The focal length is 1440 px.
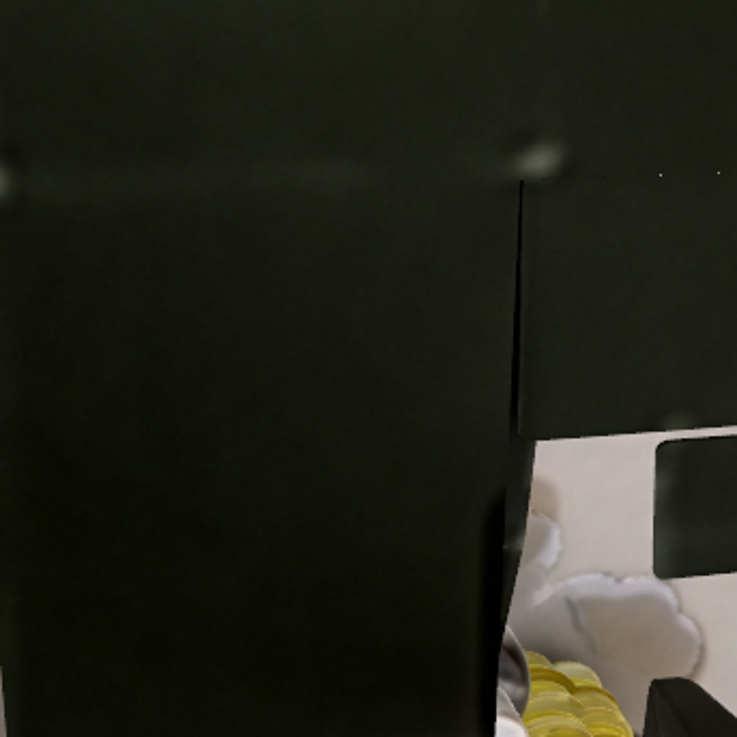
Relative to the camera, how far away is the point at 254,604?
90 mm

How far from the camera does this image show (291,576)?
90 millimetres

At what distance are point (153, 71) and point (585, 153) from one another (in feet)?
0.085

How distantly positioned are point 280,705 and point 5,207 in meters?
0.037

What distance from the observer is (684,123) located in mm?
86

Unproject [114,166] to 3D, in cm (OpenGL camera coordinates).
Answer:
(-1.4, 1.1, -7.9)

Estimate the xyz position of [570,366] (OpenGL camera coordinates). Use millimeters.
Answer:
(13, 0, -92)

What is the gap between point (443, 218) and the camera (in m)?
0.085

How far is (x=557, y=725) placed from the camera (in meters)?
0.458

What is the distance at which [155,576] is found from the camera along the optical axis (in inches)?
3.47

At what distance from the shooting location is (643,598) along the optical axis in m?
0.531

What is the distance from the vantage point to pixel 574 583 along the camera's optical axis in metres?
0.521

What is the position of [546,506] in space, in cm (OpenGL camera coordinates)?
(6.3, -4.8, -50.6)

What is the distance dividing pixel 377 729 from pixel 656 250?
0.036 metres

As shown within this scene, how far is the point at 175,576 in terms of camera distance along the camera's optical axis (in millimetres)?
88
